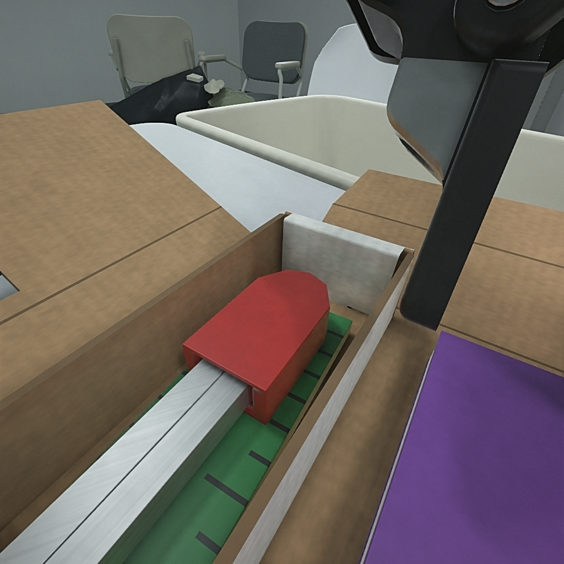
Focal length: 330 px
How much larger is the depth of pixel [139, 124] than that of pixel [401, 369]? 11.0 in.
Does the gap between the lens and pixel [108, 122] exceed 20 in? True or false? False.
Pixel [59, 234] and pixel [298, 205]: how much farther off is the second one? 4.2 in.
